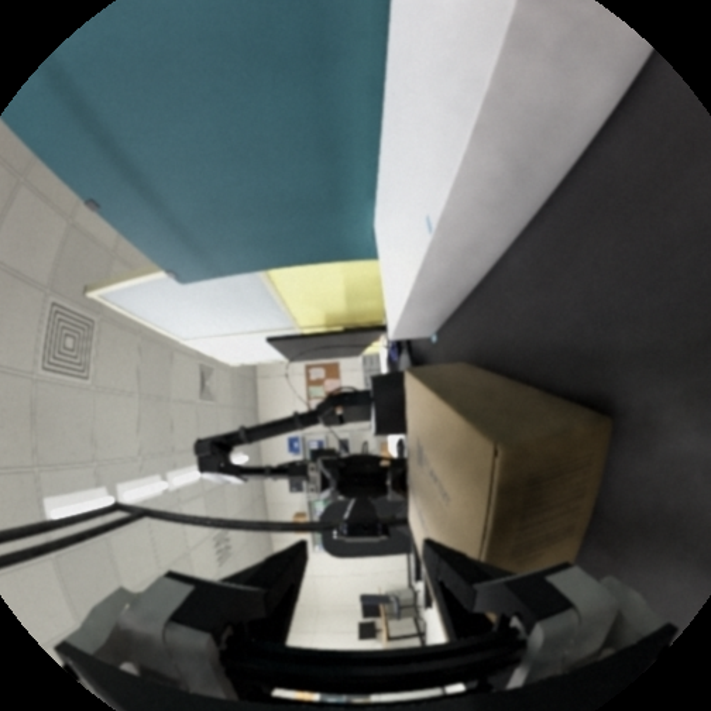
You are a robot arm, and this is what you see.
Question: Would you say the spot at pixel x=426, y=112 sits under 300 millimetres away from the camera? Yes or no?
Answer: yes

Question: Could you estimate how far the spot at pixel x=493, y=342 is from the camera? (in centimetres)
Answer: 24

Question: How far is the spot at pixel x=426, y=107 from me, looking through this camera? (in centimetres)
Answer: 13

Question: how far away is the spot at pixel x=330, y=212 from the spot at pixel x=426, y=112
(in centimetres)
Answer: 43

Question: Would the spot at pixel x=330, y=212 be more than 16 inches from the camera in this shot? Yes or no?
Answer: yes

